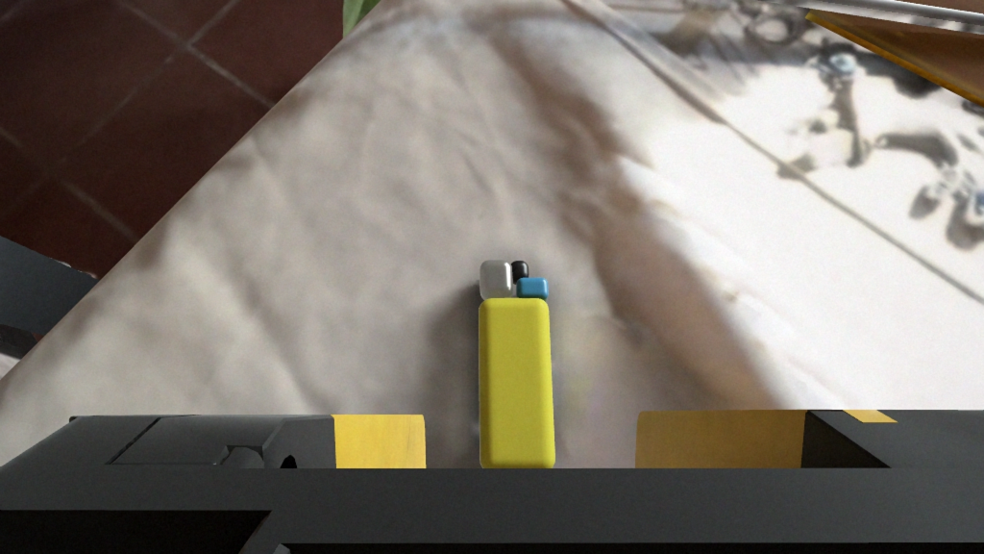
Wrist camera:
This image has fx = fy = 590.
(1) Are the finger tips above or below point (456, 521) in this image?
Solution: above
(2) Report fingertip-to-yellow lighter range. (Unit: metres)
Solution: 0.049
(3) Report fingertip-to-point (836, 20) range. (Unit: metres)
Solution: 0.193
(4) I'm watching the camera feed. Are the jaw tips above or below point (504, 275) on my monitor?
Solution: below
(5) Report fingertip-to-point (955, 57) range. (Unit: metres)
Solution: 0.208
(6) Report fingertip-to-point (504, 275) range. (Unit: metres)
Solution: 0.066
